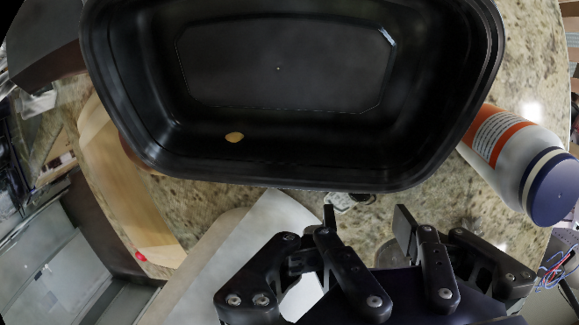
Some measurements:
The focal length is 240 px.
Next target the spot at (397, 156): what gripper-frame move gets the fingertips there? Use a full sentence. 26 millimetres right, 42 millimetres up and 14 millimetres forward to get there.
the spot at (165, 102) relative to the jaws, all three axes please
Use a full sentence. Move the gripper 154 millimetres left, 88 millimetres up and 10 millimetres forward.
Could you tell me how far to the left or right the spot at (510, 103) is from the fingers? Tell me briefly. I'd say 127 millimetres right.
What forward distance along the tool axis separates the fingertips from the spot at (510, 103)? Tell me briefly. Roughly 8 millimetres.
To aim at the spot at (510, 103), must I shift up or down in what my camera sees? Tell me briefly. Go up.
